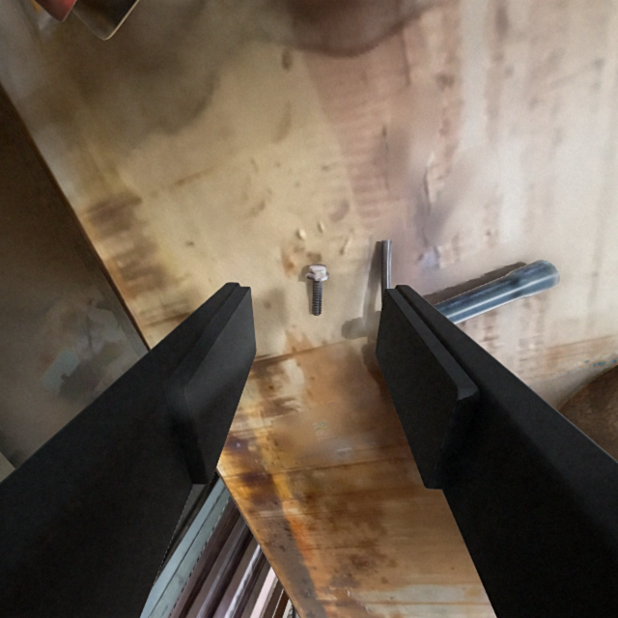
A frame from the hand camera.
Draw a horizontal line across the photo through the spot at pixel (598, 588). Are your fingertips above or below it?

Above

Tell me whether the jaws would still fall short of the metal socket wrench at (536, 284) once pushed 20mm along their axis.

Yes

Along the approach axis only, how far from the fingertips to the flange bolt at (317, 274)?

Approximately 56mm

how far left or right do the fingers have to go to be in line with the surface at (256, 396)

39mm left

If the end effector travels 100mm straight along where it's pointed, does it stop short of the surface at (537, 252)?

No

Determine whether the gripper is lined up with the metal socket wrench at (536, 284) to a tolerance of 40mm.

No

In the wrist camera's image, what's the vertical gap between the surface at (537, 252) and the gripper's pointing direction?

8mm up

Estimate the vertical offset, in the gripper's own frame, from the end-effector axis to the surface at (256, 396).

90mm down

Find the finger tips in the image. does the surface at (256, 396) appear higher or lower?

Lower

